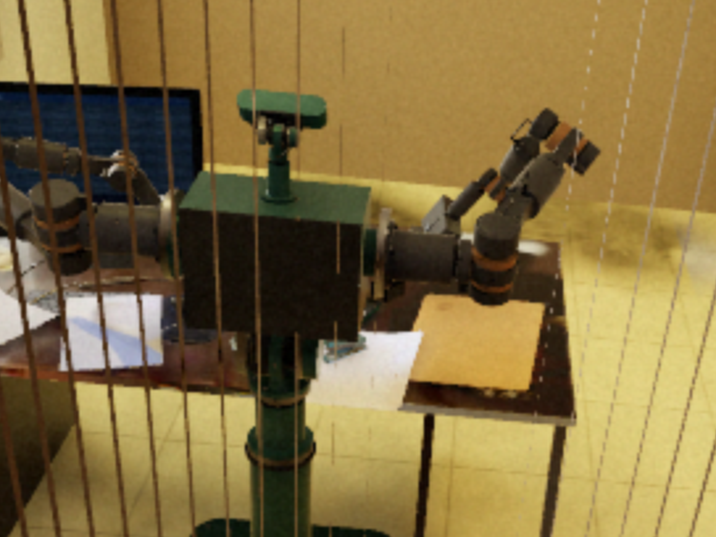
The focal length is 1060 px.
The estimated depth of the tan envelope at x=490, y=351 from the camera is 2.46 metres.
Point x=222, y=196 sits 1.96 metres from the camera.
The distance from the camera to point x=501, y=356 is 2.44 metres.
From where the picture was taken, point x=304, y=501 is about 2.24 metres away.
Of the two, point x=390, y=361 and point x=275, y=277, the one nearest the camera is point x=275, y=277.
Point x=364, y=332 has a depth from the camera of 2.52 metres.
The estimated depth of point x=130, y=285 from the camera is 2.68 metres.
